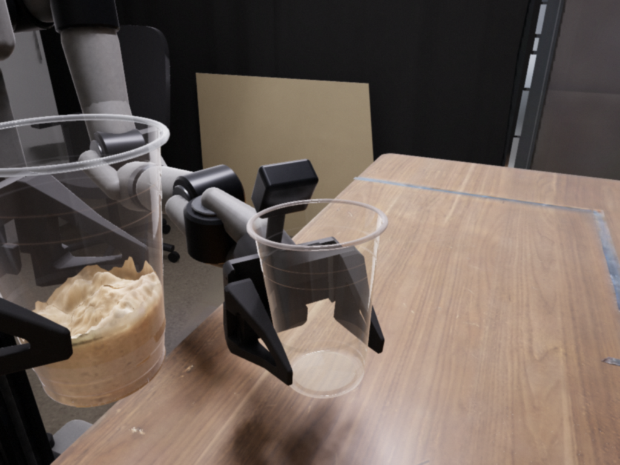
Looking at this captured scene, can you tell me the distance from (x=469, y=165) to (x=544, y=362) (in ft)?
2.265

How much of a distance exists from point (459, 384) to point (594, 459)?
0.124 metres

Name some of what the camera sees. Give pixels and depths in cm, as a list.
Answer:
- clear plastic cup [327, 293]: 29.8 cm

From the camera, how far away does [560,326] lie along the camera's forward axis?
22.20 inches

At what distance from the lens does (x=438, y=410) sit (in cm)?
44.9

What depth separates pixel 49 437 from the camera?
3.952ft

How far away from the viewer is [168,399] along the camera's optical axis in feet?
1.511

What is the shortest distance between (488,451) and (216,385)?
0.844 feet

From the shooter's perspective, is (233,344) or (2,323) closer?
(2,323)

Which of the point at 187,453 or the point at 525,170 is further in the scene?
the point at 525,170

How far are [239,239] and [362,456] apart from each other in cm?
21.3

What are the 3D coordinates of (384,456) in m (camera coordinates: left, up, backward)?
(-0.062, -0.189, -0.403)

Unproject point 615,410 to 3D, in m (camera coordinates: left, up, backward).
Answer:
(-0.286, -0.166, -0.449)

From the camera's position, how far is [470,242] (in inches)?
29.98

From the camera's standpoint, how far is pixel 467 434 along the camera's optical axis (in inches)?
16.67

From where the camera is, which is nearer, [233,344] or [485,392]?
[233,344]

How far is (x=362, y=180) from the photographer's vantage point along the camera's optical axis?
40.47 inches

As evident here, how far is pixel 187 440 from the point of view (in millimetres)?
418
